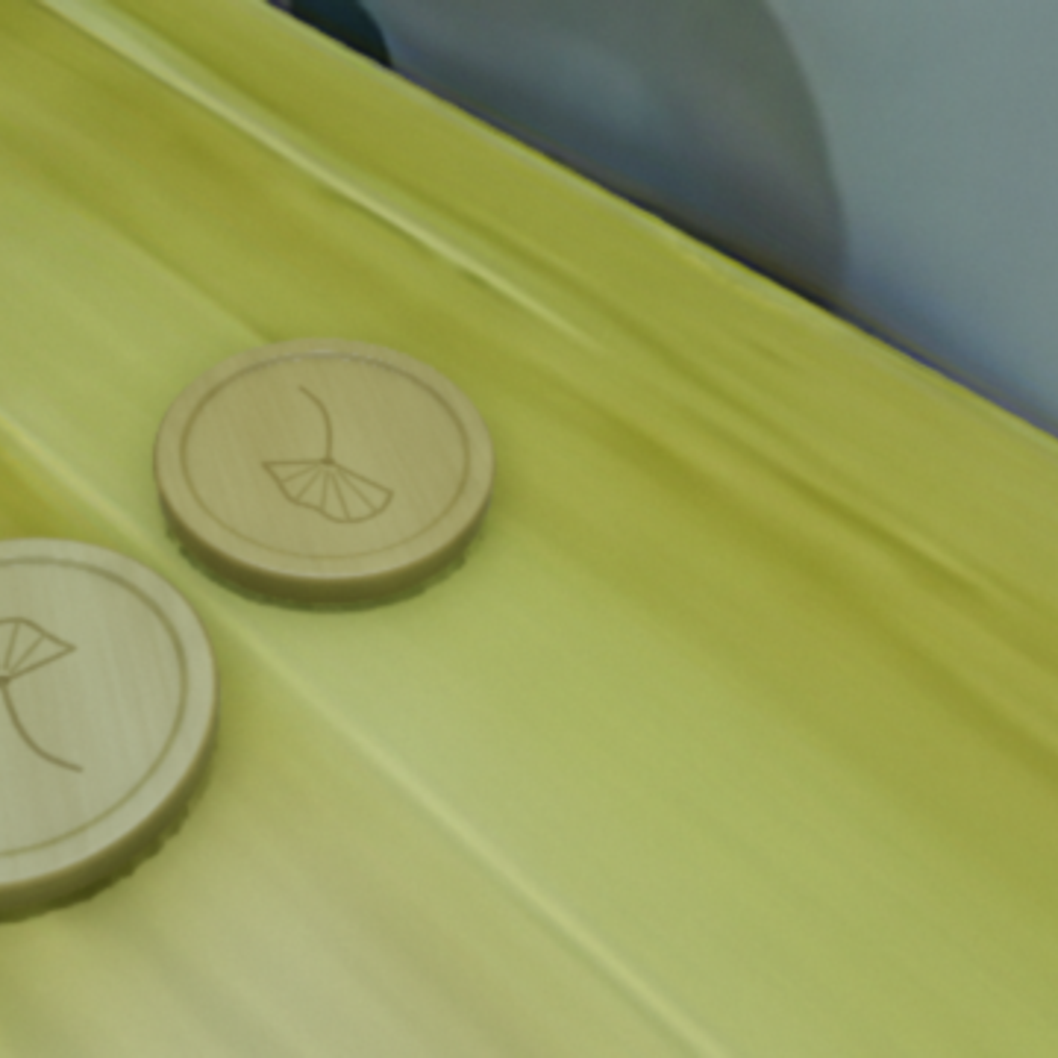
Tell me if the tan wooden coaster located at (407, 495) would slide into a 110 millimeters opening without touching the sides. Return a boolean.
True
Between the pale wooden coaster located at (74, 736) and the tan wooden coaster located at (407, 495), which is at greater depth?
The tan wooden coaster.
